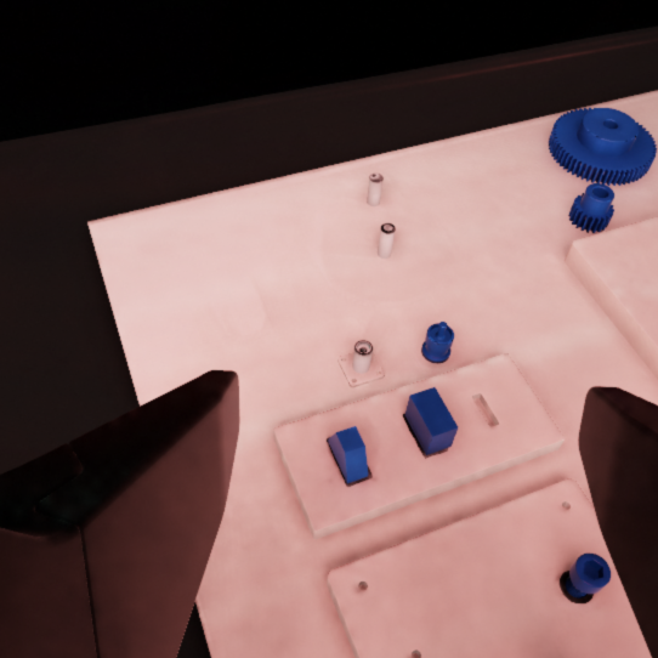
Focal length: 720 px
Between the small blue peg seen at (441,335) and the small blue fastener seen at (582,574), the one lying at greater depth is the small blue peg.
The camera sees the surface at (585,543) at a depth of 28.1 centimetres.
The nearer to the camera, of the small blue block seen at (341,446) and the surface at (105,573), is the surface at (105,573).
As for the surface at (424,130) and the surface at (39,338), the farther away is the surface at (424,130).
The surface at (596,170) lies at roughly 42.0 centimetres from the camera.
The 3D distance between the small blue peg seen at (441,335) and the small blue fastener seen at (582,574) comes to 12.1 centimetres.
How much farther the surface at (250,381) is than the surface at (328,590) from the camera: 5.6 centimetres.
